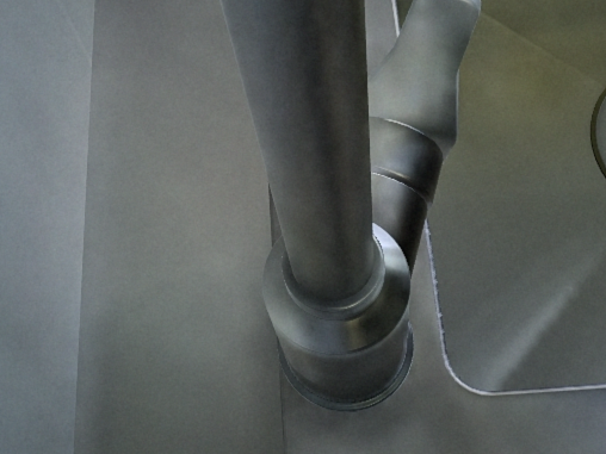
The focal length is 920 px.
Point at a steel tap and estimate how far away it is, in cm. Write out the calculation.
Pixel: (348, 342)
Opposite edges: (274, 329), (409, 310)
Span in the image = sqrt((409 - 274)^2 + (329 - 310)^2) = 136 px
Real span ≈ 4.0 cm
Depth = focal length * real span / span in the image = 920 * 4.0 / 136 = 27.1 cm
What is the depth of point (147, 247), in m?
0.366
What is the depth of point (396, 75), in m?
0.281
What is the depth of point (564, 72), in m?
0.562
